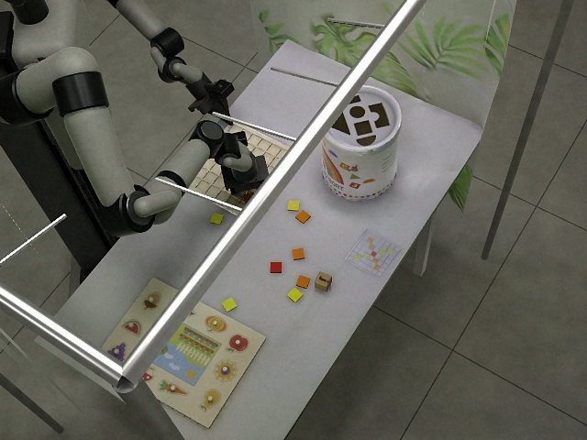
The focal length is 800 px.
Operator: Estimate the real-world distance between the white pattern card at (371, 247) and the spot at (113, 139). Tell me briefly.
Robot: That's roughly 2 ft.
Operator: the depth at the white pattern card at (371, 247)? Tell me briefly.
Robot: About 6 ft.
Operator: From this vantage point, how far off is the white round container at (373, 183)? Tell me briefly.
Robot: Estimated at 6 ft.
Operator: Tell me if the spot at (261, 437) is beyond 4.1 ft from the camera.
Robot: Yep.
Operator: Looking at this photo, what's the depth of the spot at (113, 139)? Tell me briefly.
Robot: About 5 ft from the camera.
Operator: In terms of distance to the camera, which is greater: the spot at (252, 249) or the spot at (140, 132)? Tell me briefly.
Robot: It would be the spot at (140, 132).
